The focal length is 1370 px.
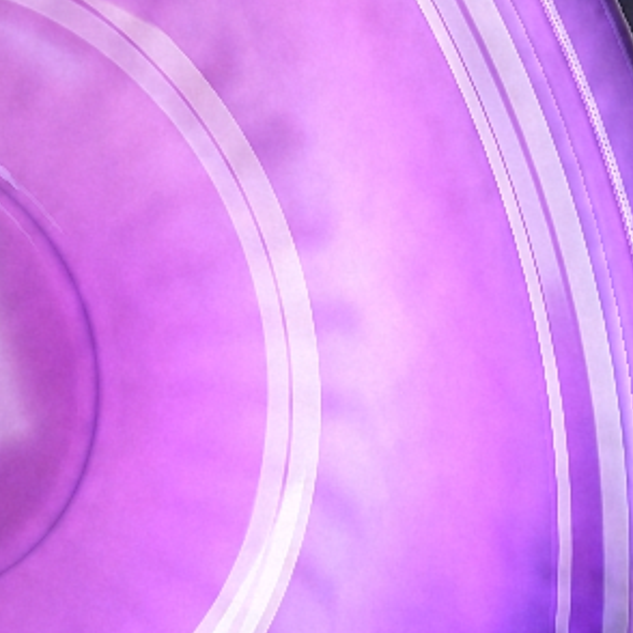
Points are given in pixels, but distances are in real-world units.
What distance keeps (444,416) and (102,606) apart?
119 millimetres

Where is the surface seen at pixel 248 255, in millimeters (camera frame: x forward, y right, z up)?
(286, -14, 13)

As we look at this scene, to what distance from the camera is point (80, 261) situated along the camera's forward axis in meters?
0.294

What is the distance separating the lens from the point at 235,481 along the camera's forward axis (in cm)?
29.5

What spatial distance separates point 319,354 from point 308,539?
0.039m

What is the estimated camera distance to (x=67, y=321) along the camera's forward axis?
0.295 meters

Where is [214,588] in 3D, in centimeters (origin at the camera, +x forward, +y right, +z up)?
(30.1, -2.2, -5.9)

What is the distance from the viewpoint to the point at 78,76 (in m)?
0.288

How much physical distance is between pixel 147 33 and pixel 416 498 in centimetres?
11.1

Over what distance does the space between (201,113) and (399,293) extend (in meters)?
0.072

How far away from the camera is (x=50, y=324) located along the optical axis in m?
0.296

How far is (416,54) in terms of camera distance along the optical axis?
0.179 m

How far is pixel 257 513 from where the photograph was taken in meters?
0.295

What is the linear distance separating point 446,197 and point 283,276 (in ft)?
0.320

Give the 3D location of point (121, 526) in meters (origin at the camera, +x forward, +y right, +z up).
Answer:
(0.303, -0.042, -0.045)

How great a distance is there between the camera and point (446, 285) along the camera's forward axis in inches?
8.04

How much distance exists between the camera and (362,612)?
263 mm
